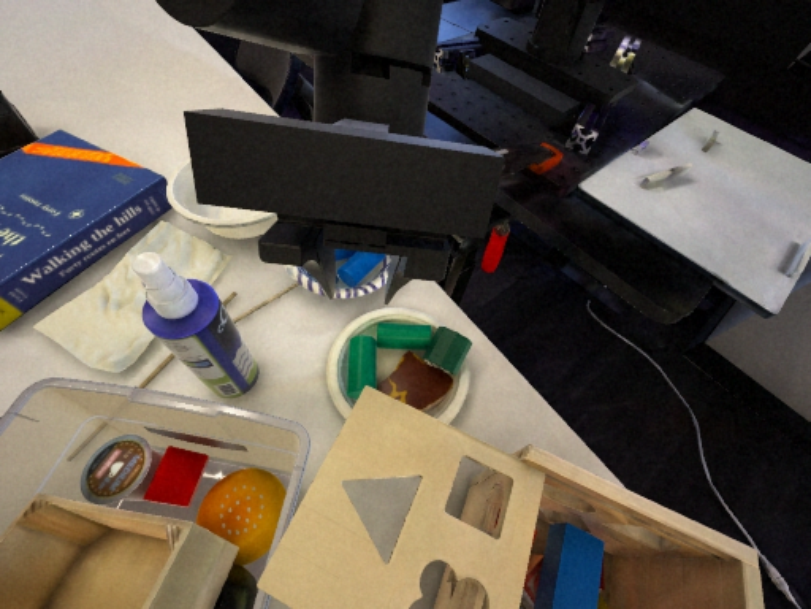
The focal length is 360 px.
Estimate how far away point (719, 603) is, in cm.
20.8
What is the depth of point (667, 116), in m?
0.46
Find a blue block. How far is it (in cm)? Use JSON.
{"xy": [561, 576], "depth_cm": 25.0}
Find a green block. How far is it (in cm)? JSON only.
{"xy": [355, 381], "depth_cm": 35.3}
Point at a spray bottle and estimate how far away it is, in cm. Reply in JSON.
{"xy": [203, 335], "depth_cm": 26.5}
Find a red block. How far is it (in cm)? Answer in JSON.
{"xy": [178, 463], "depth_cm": 29.5}
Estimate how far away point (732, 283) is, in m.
0.31
